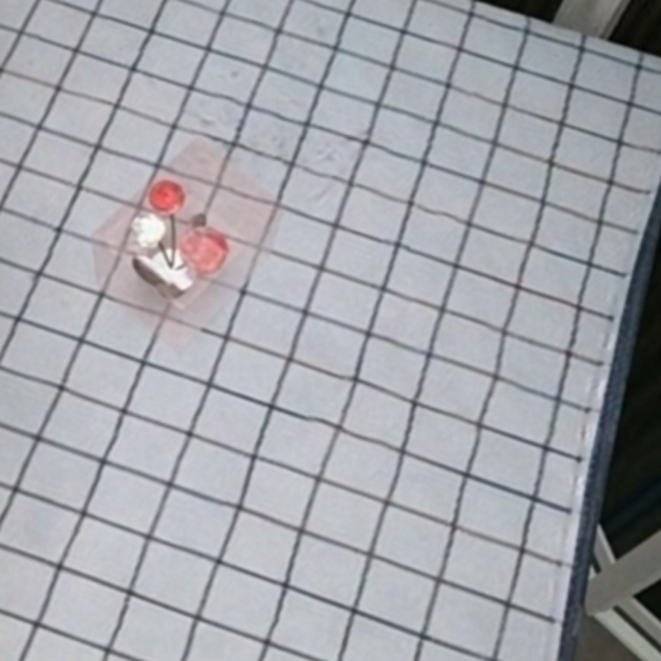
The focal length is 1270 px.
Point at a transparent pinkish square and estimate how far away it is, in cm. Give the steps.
Pixel: (196, 214)
Edge pixels: (122, 306), (247, 175)
Size in the image = √((247 − 122)² + (306 − 175)²) = 181 px
Real size ≈ 13.0 cm
Depth = focal length × real size / size in the image = 1270 × 13.0 / 181 = 91.2 cm
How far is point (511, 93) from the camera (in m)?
1.04
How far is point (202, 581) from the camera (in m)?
0.84
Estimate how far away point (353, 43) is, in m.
1.04
